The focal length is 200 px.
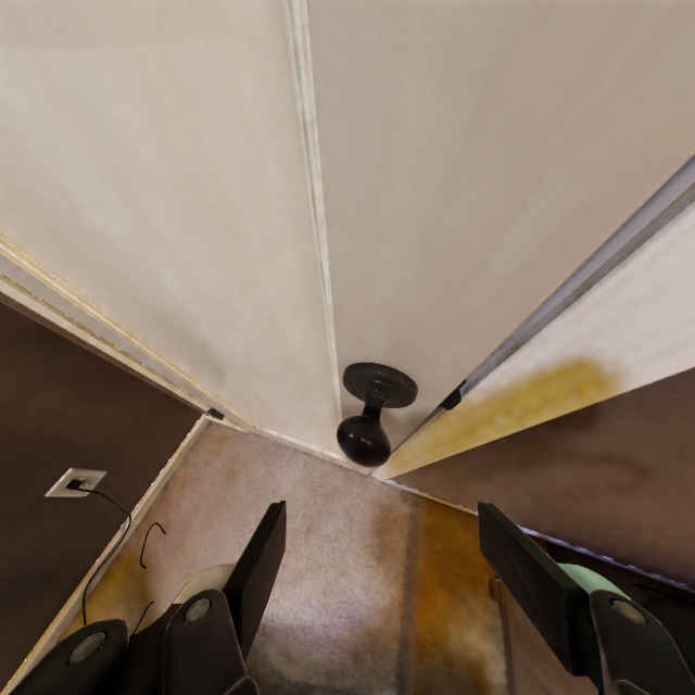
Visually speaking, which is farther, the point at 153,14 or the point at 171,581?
the point at 171,581

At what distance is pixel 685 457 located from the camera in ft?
0.501

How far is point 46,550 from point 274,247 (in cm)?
112.8

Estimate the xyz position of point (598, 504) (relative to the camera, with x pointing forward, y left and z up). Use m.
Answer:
(0.297, -0.366, -0.228)

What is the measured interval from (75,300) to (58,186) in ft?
0.794

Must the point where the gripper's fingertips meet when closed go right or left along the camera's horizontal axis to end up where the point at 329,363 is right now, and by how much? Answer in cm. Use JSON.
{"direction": "left", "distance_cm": 3.4}

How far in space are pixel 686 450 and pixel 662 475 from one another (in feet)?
0.217

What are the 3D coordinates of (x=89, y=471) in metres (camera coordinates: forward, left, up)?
(0.628, 0.793, -0.382)

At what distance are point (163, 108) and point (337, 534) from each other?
1088 mm

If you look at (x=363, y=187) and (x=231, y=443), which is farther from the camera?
(x=231, y=443)

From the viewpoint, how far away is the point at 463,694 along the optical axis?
591 mm

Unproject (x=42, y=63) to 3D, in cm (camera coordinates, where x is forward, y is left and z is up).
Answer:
(8.6, 12.8, 11.9)

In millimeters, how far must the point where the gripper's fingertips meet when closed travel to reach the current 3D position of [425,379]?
91

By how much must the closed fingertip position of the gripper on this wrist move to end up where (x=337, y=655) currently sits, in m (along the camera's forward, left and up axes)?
(0.526, 0.047, -0.871)

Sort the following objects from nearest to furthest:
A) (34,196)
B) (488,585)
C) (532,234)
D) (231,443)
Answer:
(532,234)
(34,196)
(488,585)
(231,443)

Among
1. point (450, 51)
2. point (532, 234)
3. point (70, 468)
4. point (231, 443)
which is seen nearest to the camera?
point (450, 51)

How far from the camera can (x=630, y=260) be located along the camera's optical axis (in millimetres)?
71

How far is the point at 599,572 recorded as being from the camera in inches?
28.83

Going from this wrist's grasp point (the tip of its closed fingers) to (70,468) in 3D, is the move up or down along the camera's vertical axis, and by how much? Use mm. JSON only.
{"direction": "down", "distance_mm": 268}

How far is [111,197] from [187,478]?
116.5 cm

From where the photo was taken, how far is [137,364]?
0.479 metres

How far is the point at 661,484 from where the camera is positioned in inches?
7.72

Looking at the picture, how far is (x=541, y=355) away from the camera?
114mm

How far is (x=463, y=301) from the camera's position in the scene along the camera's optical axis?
98 mm

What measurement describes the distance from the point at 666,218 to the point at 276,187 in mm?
139

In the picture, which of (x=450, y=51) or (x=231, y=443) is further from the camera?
(x=231, y=443)

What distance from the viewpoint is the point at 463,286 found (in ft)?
0.301
